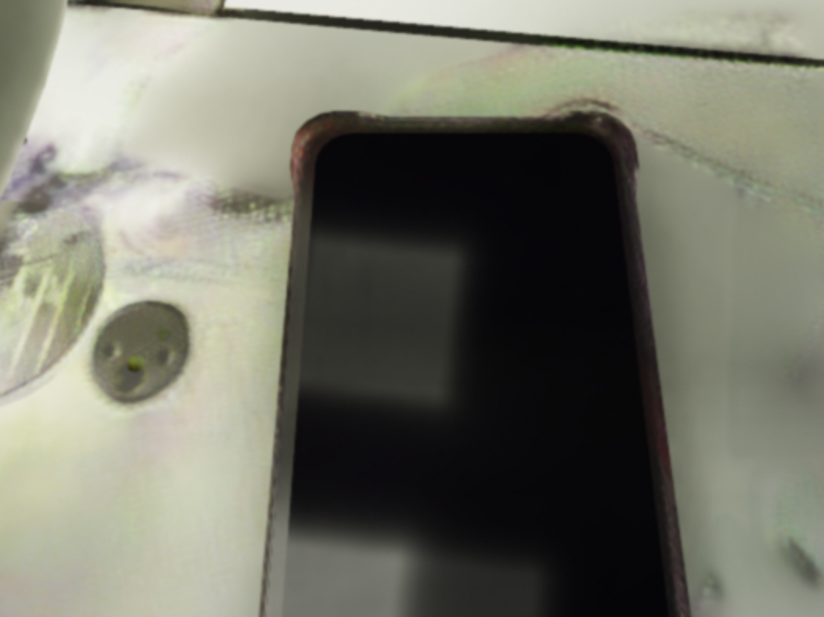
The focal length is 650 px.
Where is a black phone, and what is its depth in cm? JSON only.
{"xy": [534, 406], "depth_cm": 13.1}
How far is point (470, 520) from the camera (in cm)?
12.3
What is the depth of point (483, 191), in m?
0.149
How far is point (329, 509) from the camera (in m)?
0.124
